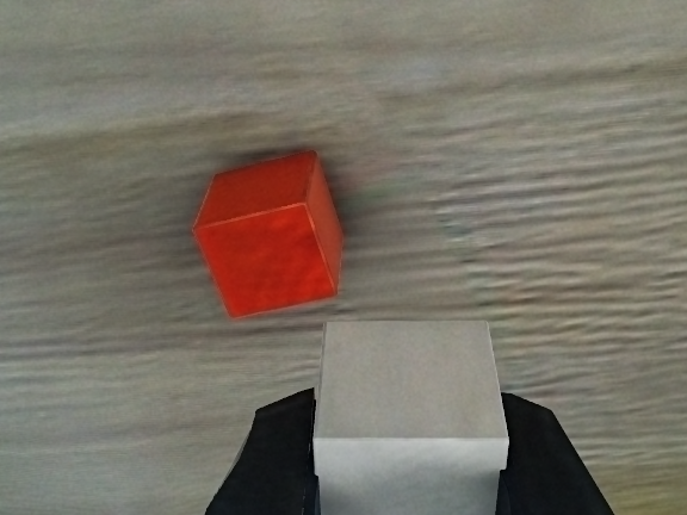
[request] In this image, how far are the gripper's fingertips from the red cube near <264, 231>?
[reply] roughly 76 millimeters
